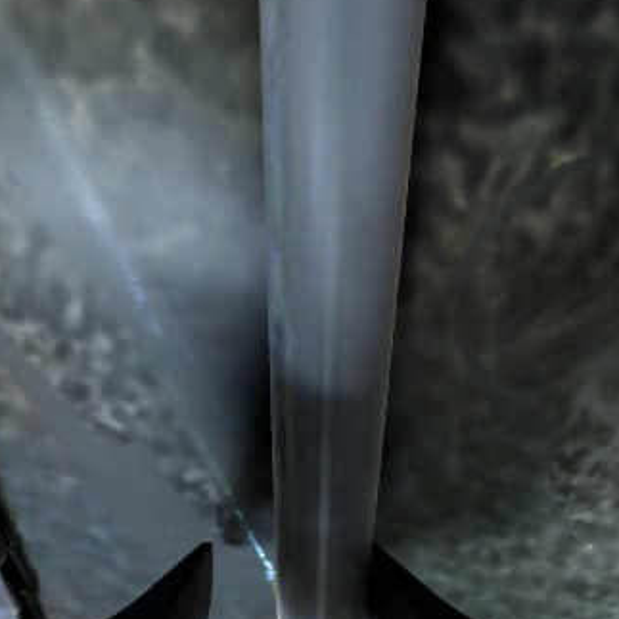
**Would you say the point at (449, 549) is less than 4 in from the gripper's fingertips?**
yes

